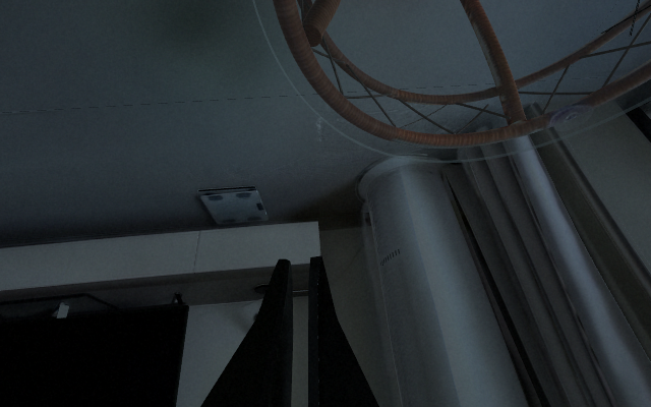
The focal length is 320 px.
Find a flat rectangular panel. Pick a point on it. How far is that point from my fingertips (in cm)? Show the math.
Where the fingertips would meet: pixel (303, 278), depth ~ 13.3 cm
Flat rectangular panel: pixel (225, 208), depth ~ 146.1 cm
Ahead = object depth - fingertip depth = 146.1 - 13.3 = 132.8 cm
Right of the fingertips ~ -44.9 cm
Down from the fingertips ~ -1.0 cm
Distance = sqrt(ahead**2 + right**2 + down**2) = sqrt(132.8**2 + (-44.9)**2 + (-1.0)**2) = 140.2 cm
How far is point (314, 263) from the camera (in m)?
0.12
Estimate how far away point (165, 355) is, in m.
1.13
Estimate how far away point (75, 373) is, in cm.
110.1
